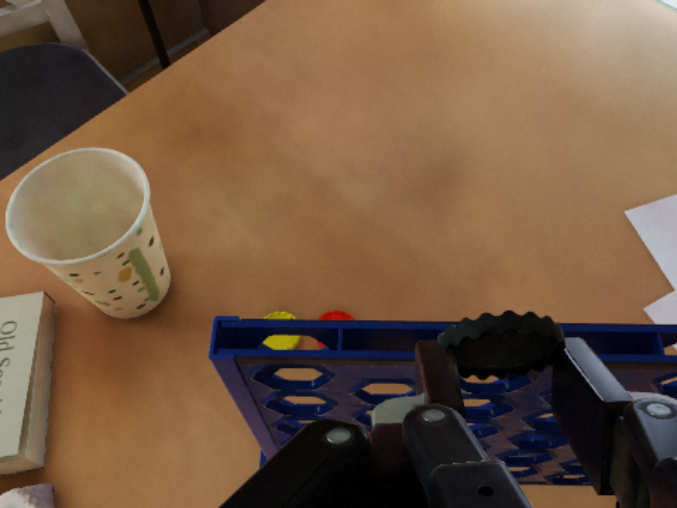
the white paper near [673, 239] behind the black token near [521, 335] (depth) - 35.4 cm.
farther object (the spot at pixel [416, 201] | the spot at pixel [38, 339]) - The spot at pixel [416, 201].
the paper cup near [95, 191] ↔ the black token near [521, 335] distance - 38.2 cm.
distance from camera to the paper cup near [95, 191] - 45.9 cm.
the spot at pixel [398, 268] depth estimate - 50.1 cm.
the spot at pixel [148, 154] depth (from camera) - 56.9 cm.
measured distance the white paper near [673, 239] to the spot at pixel [576, 328] - 34.9 cm.
camera distance difference the spot at pixel [126, 143] vs the spot at pixel [576, 328] - 36.7 cm.
